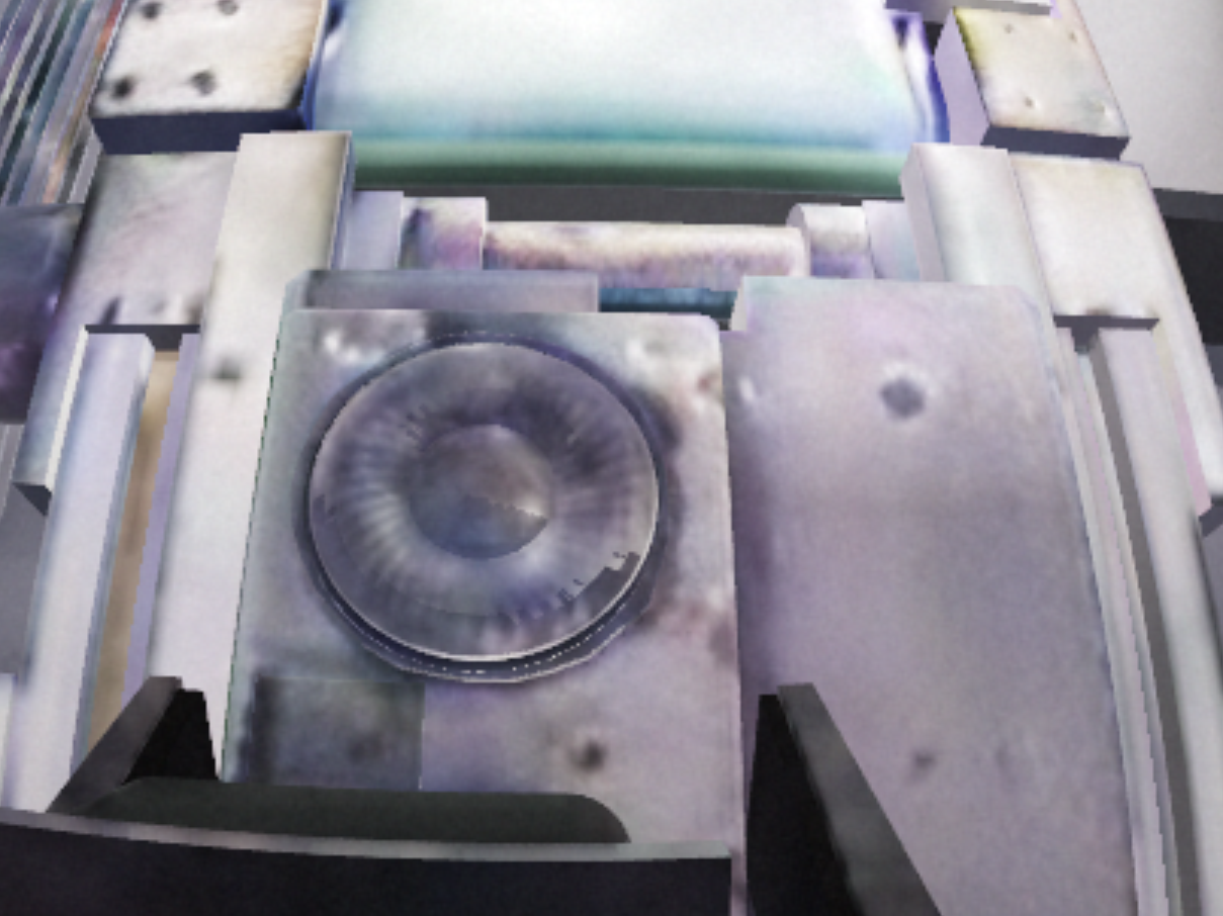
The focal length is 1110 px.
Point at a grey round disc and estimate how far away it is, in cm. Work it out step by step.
Position in the image: (499, 480)
Endpoints: (310, 501), (657, 501)
Size in pixels = 657 - 310 = 347 px
Actual size ≈ 4.5 cm
Depth = focal length * actual size / size in pixels = 1110 * 4.5 / 347 = 14.4 cm
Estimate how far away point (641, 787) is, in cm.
12.5
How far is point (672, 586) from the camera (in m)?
0.138
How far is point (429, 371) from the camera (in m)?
0.149
